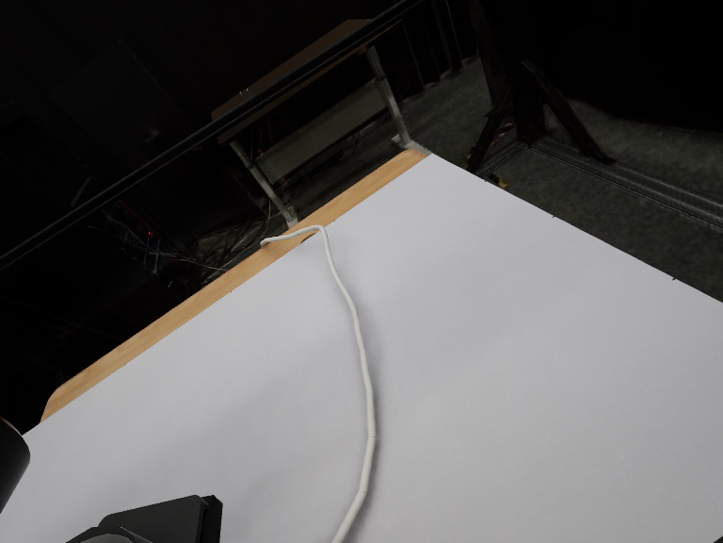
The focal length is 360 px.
Q: Which is further into the scene, the surface at x=96, y=421 or the surface at x=516, y=75?
[1] the surface at x=516, y=75 [2] the surface at x=96, y=421
A: 1
Q: Using depth, how far is the surface at x=8, y=534 from the surface at x=516, y=75?
[1] 2496 mm [2] 1163 mm [3] 793 mm [4] 1703 mm
A: 4
Q: Distance to the surface at x=25, y=196 exceeds distance to the surface at x=8, y=534 by how much?
[1] 836 mm [2] 1345 mm
A: 1
Q: So which is further, the surface at x=583, y=361 or the surface at x=493, y=518?
[1] the surface at x=493, y=518 [2] the surface at x=583, y=361
A: 2
Q: How far away does the surface at x=482, y=521 sit from the point where this was shot?
[1] 119 mm [2] 515 mm [3] 248 mm
A: 3
